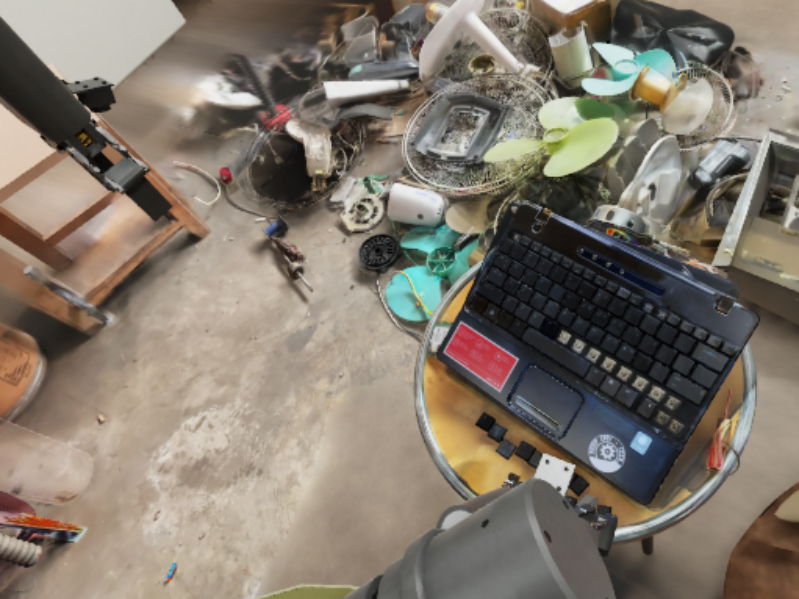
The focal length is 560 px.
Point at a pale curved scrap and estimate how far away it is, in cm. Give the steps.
Location: (643, 180)
Endpoints: (614, 156), (678, 188)
Size in the image = sqrt((678 - 614)^2 + (188 - 156)^2) = 72 px
True size: about 16.3 cm
Depth = focal length * true size / size in the image = 560 * 16.3 / 72 = 126.8 cm
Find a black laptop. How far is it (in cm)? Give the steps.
Location: (668, 368)
Endpoints: (480, 276), (705, 412)
Size in the image = sqrt((705 - 480)^2 + (412 - 276)^2) = 263 px
True size: about 27.4 cm
Depth = focal length * true size / size in the image = 560 * 27.4 / 263 = 58.3 cm
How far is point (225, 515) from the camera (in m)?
1.217
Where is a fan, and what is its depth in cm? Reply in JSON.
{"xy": [651, 69], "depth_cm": 136.7}
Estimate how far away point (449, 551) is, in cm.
21.3
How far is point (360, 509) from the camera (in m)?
1.160
